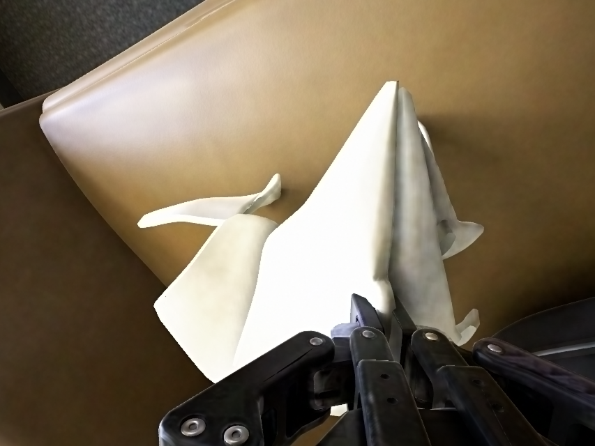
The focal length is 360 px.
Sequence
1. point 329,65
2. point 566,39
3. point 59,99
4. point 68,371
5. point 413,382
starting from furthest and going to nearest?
point 68,371, point 59,99, point 329,65, point 566,39, point 413,382

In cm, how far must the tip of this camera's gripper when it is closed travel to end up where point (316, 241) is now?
4.2

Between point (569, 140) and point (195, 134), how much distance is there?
0.283 metres

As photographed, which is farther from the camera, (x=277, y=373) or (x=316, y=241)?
(x=316, y=241)

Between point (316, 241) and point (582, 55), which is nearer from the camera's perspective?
point (316, 241)

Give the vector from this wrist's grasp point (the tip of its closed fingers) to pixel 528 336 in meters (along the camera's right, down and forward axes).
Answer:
(0.135, 0.043, 0.097)

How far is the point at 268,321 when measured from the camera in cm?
20.9

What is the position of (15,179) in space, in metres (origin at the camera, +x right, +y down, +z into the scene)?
(-0.334, -0.052, 0.423)

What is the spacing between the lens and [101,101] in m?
0.368

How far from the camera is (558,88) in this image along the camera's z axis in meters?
0.209

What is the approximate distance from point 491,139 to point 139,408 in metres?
0.566

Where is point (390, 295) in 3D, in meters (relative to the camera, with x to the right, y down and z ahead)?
(0.038, 0.030, 0.147)

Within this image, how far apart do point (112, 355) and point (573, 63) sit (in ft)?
1.898

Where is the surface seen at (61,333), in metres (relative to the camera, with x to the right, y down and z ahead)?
(-0.296, 0.139, 0.447)

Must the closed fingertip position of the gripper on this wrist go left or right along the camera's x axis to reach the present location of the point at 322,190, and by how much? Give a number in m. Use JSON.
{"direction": "left", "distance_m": 0.025}

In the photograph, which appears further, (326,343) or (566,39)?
(566,39)

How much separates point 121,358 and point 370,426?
1.743 feet

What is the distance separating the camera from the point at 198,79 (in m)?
0.301

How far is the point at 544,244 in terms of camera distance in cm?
27.5

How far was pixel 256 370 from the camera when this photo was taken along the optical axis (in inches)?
3.93

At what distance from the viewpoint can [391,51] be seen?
8.99 inches

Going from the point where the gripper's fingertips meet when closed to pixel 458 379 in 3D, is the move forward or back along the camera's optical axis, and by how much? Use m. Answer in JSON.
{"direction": "back", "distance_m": 0.076}

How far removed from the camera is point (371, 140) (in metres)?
0.136

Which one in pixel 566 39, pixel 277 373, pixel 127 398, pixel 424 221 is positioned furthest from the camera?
pixel 127 398

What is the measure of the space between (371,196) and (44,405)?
489 mm

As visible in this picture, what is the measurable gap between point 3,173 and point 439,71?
1.546 ft

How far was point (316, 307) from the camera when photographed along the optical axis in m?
0.191
